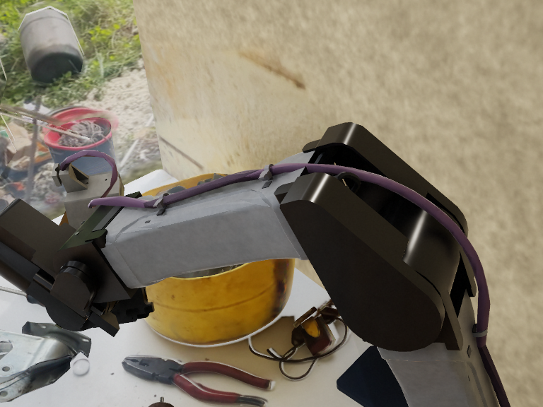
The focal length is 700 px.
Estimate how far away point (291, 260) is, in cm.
90.9
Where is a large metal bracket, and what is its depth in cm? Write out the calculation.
Location: (54, 355)
Edge pixels: (31, 322), (45, 386)
Size in the image = √((45 - 31)² + (386 - 322)²) = 66 px
Physical size ≈ 8.4 cm
Depth = focal length × physical size / size in the image = 700 × 8.4 / 66 = 89.1 cm
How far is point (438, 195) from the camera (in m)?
0.457
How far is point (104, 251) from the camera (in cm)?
53.5
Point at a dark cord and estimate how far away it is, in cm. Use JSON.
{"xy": [274, 358], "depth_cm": 88.4}
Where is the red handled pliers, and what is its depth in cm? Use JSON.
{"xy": [160, 372], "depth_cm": 87.5}
